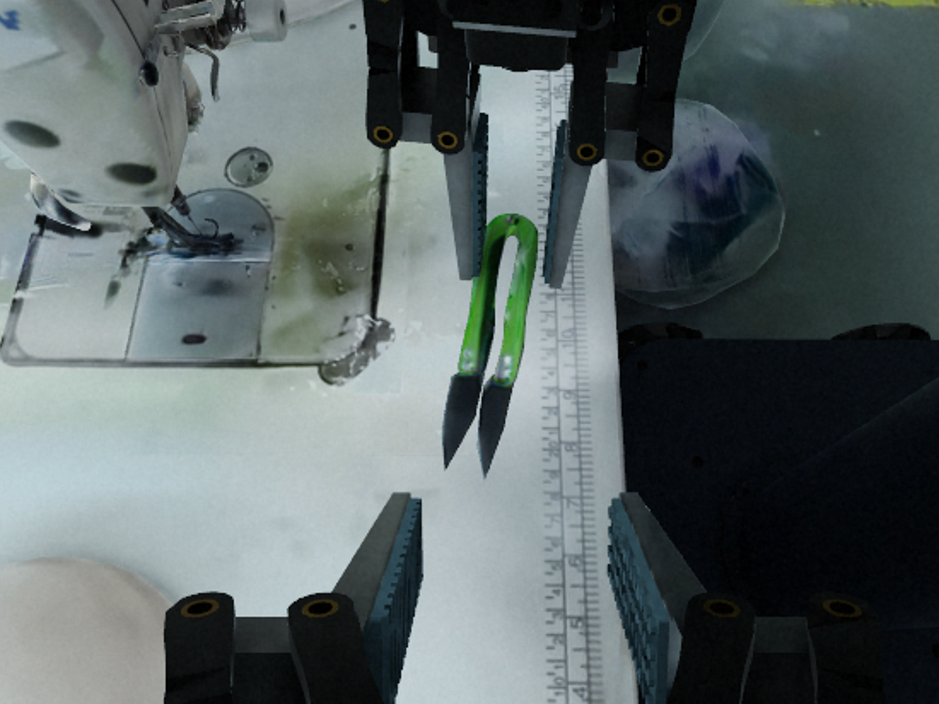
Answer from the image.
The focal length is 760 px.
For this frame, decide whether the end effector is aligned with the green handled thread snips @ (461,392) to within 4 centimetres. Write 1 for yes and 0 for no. 1
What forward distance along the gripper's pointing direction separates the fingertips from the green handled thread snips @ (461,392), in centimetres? 8.3 centimetres
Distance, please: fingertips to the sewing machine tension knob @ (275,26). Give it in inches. 8.5 inches
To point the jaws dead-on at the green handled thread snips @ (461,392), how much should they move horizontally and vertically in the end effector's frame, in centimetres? 1.8 centimetres left, then 1.9 centimetres up
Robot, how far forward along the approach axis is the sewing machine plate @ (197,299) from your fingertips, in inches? 7.7 inches
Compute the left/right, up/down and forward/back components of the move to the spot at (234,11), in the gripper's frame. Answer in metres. 0.108 metres left, then 0.161 metres up, then 0.125 metres forward
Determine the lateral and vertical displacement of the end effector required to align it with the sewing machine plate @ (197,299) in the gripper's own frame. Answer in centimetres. 15.9 centimetres left, then 4.0 centimetres up
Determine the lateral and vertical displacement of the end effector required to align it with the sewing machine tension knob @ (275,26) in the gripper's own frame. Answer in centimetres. 9.1 centimetres left, then 15.4 centimetres up
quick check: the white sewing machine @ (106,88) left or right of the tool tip Left
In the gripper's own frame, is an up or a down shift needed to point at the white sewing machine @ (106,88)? Up
